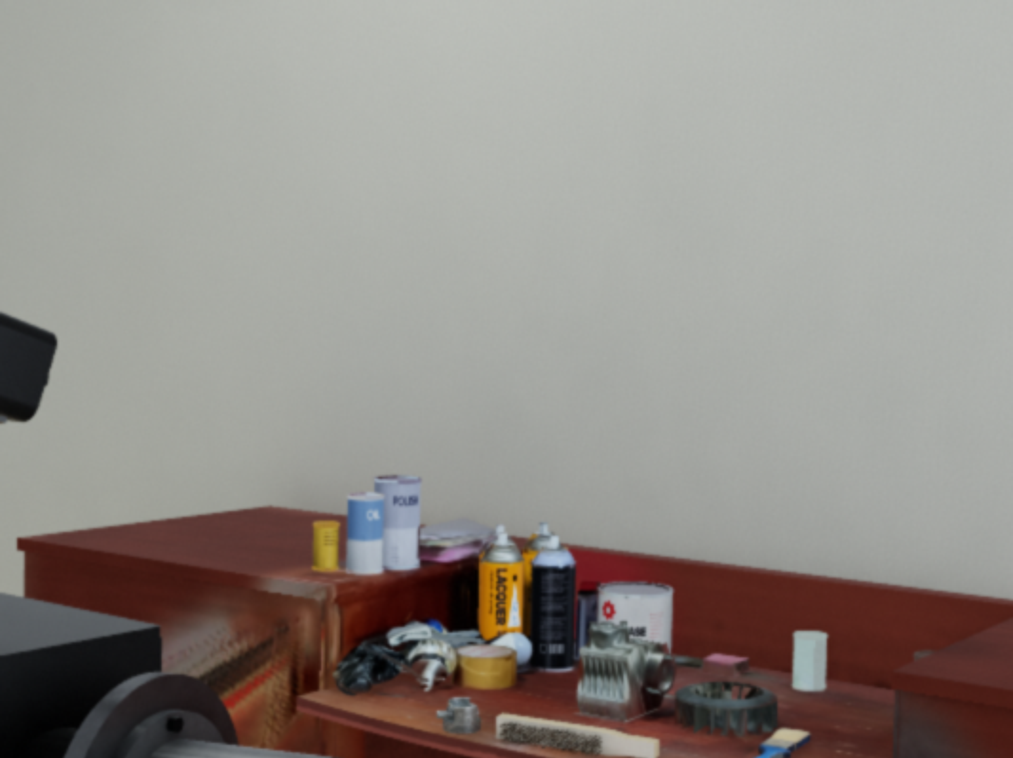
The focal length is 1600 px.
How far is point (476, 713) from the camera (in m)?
2.067
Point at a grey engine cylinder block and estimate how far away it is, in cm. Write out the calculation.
Pixel: (618, 684)
Endpoints: (579, 668), (674, 676)
Size in pixels = sqrt((674 - 579)^2 + (676 - 668)^2) = 95 px
Real size ≈ 13.5 cm
Distance = focal length * real size / size in pixels = 1600 * 13.5 / 95 = 227.4 cm
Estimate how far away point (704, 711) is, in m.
2.114
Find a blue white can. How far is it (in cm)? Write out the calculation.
Pixel: (369, 557)
Endpoints: (364, 511), (364, 573)
Size in pixels = 573 - 511 = 62 px
Real size ≈ 9.2 cm
Distance = focal length * real size / size in pixels = 1600 * 9.2 / 62 = 237.4 cm
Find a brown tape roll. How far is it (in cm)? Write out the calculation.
Pixel: (472, 669)
Endpoints: (456, 666), (516, 666)
Size in pixels = 516 - 456 = 60 px
Real size ≈ 8.7 cm
Distance = focal length * real size / size in pixels = 1600 * 8.7 / 60 = 232.0 cm
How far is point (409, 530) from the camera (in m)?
2.417
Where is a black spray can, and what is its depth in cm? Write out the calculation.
Pixel: (557, 599)
Endpoints: (553, 535), (553, 672)
Size in pixels = 672 - 535 = 137 px
Real size ≈ 20.5 cm
Distance = focal length * real size / size in pixels = 1600 * 20.5 / 137 = 239.4 cm
